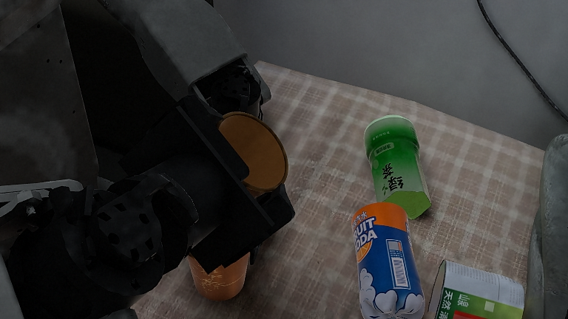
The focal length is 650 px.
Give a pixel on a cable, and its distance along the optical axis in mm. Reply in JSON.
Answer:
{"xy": [489, 22], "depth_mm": 837}

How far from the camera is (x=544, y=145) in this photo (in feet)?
3.070

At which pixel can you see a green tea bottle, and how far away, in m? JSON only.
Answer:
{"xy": [410, 192], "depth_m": 0.798}

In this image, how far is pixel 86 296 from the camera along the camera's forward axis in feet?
1.005

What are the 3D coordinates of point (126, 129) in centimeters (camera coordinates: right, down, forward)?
(-36.4, -6.9, 149.1)

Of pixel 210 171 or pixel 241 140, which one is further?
pixel 241 140

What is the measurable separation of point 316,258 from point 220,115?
0.940 ft

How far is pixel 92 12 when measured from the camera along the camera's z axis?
50.53 inches

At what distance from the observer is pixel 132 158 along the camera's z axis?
0.452 metres

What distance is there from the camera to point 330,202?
788mm

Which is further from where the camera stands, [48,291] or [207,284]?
[207,284]

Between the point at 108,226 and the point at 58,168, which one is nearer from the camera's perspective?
the point at 108,226

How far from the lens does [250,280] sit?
0.709 meters

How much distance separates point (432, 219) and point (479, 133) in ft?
0.581

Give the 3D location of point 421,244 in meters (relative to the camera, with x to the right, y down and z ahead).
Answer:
(0.160, 0.099, 0.754)

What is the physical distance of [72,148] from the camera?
2.630ft

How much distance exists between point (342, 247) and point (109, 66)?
0.811 meters

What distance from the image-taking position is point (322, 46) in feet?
3.294

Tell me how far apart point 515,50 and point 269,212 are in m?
0.542
